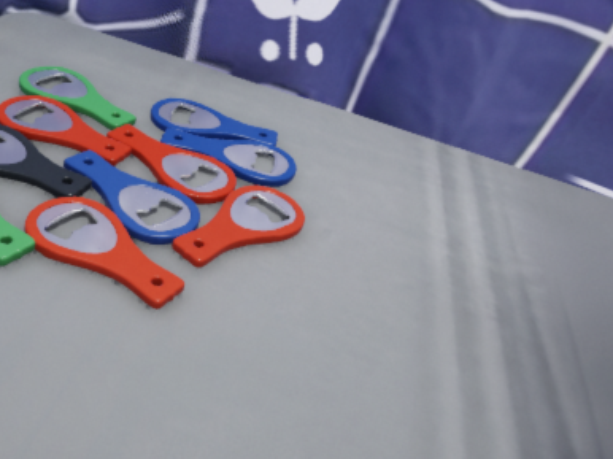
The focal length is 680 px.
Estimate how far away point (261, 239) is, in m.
0.392
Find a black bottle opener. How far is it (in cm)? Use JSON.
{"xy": [21, 151], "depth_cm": 41.0}
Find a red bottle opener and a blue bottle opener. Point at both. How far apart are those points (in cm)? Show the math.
Red bottle opener: pixel (111, 245), depth ≈ 35.6 cm
Blue bottle opener: pixel (129, 202), depth ≈ 39.1 cm
Offset across the image ≈ 2.0 cm
Depth offset = 39.1 − 35.6 = 3.5 cm
Straight-line distance = √(offset across the image² + depth offset²) = √(2.0² + 3.5²) = 4.0 cm
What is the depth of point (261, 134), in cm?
49.9
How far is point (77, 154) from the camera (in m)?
0.419
